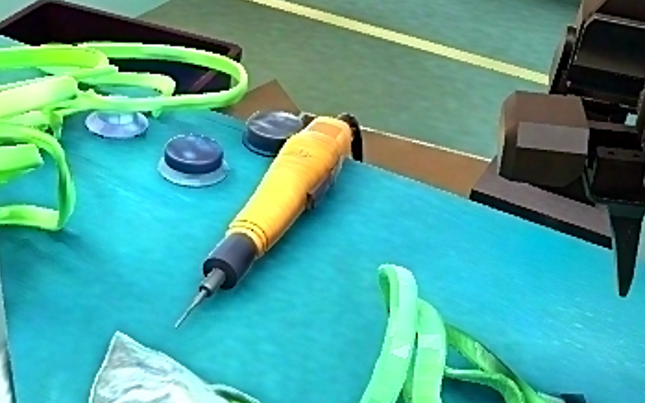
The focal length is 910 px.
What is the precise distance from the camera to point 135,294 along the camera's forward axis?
0.605 meters

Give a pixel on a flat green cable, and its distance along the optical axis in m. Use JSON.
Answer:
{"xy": [403, 300], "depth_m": 0.429}

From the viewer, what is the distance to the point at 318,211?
0.716m

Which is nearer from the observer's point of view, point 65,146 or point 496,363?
point 496,363

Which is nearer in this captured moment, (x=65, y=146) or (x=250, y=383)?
(x=250, y=383)

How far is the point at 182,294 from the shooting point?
0.611 m

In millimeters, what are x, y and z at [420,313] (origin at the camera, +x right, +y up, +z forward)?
(51, -58, 469)

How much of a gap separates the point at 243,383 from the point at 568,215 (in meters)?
0.345

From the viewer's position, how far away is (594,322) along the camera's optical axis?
2.091 feet

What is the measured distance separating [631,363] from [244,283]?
269mm

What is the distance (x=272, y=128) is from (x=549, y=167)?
378 mm

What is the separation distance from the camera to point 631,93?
712mm

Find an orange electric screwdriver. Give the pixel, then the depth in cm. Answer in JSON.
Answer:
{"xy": [316, 146], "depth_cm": 72.5}

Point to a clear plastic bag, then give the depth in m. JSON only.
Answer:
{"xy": [122, 398], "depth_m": 0.506}

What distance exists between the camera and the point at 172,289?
0.615 meters

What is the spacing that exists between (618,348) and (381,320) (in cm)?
16.5

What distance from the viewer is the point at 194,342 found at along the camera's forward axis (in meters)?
0.572

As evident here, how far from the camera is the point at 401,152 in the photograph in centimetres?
151.4

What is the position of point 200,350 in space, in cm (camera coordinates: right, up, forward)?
(-7.7, -9.4, 56.7)
